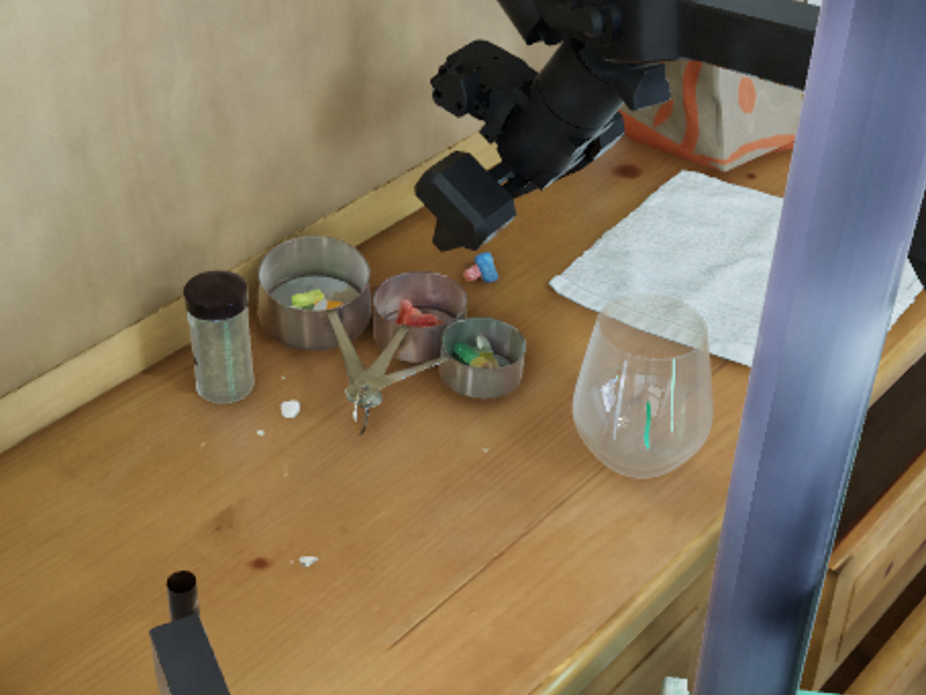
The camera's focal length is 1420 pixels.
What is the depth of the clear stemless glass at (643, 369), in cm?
92.1
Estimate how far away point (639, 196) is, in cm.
121.7
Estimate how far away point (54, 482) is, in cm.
93.9
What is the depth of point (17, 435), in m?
0.965
